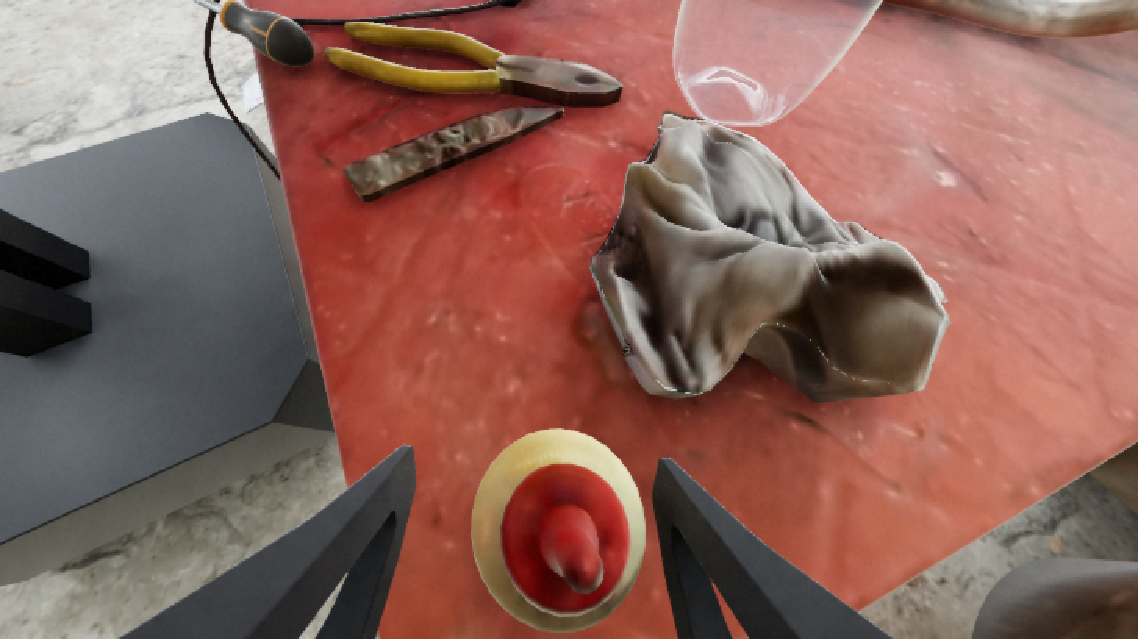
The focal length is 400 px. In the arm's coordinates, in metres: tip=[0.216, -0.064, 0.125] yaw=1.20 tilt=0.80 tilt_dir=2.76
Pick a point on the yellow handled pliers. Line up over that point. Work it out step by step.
Yellow handled pliers: at (582, 91)
Going straight down, the gripper lands at: (532, 467)
Gap right in the image ~ 0.019 m
Gap up in the image ~ 0.199 m
Image right, in the arm's axes = (cos(yaw), sin(yaw)) = (cos(1.20), sin(1.20)) = (0.362, 0.932)
Image up, in the arm's axes = (-sin(yaw), cos(yaw)) = (-0.932, 0.362)
Move = gap right * image right + gap up * image up = 0.019 * (0.362, 0.932) + 0.199 * (-0.932, 0.362) = (-0.179, 0.090) m
New position = tip + move = (0.216, -0.064) + (-0.179, 0.090) = (0.037, 0.026) m
Length of the move = sqrt((-0.179)**2 + 0.090**2) = 0.200 m
Lined up to begin with (within 0.02 m)? 0.200 >= 0.02, so no
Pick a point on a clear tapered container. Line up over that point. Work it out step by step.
Clear tapered container: at (774, 24)
Going straight down, the gripper lands at: (532, 467)
Gap right in the image ~ 0.101 m
Gap up in the image ~ 0.187 m
Image right, in the arm's axes = (cos(yaw), sin(yaw)) = (cos(1.20), sin(1.20)) = (0.362, 0.932)
Image up, in the arm's axes = (-sin(yaw), cos(yaw)) = (-0.932, 0.362)
Move = gap right * image right + gap up * image up = 0.101 * (0.362, 0.932) + 0.187 * (-0.932, 0.362) = (-0.138, 0.162) m
New position = tip + move = (0.216, -0.064) + (-0.138, 0.162) = (0.078, 0.098) m
Length of the move = sqrt((-0.138)**2 + 0.162**2) = 0.213 m
Lined up to begin with (within 0.02 m)? 0.213 >= 0.02, so no
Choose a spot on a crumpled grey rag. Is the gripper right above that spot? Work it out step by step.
Crumpled grey rag: at (844, 317)
Going straight down, the gripper lands at: (532, 467)
Gap right in the image ~ 0.110 m
Gap up in the image ~ 0.054 m
Image right, in the arm's axes = (cos(yaw), sin(yaw)) = (cos(1.20), sin(1.20)) = (0.362, 0.932)
Image up, in the arm's axes = (-sin(yaw), cos(yaw)) = (-0.932, 0.362)
Move = gap right * image right + gap up * image up = 0.110 * (0.362, 0.932) + 0.054 * (-0.932, 0.362) = (-0.011, 0.122) m
New position = tip + move = (0.216, -0.064) + (-0.011, 0.122) = (0.205, 0.058) m
Length of the move = sqrt((-0.011)**2 + 0.122**2) = 0.122 m
Lined up (within 0.02 m)? 0.122 >= 0.02, so no
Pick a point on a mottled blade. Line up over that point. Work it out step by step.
Mottled blade: at (377, 180)
Going straight down, the gripper lands at: (532, 467)
Gap right in the image ~ -0.087 m
Gap up in the image ~ 0.133 m
Image right, in the arm's axes = (cos(yaw), sin(yaw)) = (cos(1.20), sin(1.20)) = (0.362, 0.932)
Image up, in the arm's axes = (-sin(yaw), cos(yaw)) = (-0.932, 0.362)
Move = gap right * image right + gap up * image up = -0.087 * (0.362, 0.932) + 0.133 * (-0.932, 0.362) = (-0.155, -0.033) m
New position = tip + move = (0.216, -0.064) + (-0.155, -0.033) = (0.061, -0.097) m
Length of the move = sqrt((-0.155)**2 + (-0.033)**2) = 0.158 m
Lined up to begin with (within 0.02 m)? 0.158 >= 0.02, so no
